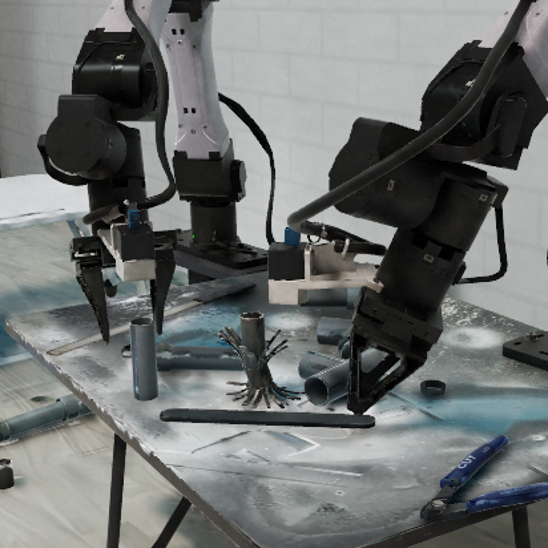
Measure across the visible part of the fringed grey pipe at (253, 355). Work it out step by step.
Real span ~ 8.3 cm
Opposite edges: (241, 315), (269, 408)
Span in pixels = sqrt((269 - 241)**2 + (408 - 315)**2) = 97 px
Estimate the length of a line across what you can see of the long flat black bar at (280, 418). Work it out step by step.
Real span ~ 18.0 cm
Opposite edges: (159, 414), (374, 422)
Span in pixels = sqrt((374 - 159)**2 + (422 - 414)**2) = 215 px
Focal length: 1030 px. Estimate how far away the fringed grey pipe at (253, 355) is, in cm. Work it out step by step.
Distance = focal length * real span / span in pixels = 1030 * 8.3 / 97 = 88.1 cm
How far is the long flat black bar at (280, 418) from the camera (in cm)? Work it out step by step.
Distance = focal length * real span / span in pixels = 1030 * 18.0 / 215 = 86.2 cm
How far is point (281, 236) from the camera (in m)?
1.967
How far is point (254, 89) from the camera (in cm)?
196.1
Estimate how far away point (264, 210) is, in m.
2.006
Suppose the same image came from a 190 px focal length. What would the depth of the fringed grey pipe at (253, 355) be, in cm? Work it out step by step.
Distance = focal length * real span / span in pixels = 190 * 8.3 / 97 = 16.3 cm
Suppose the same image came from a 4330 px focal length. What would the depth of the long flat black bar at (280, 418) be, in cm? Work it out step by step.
Distance = focal length * real span / span in pixels = 4330 * 18.0 / 215 = 362.5 cm
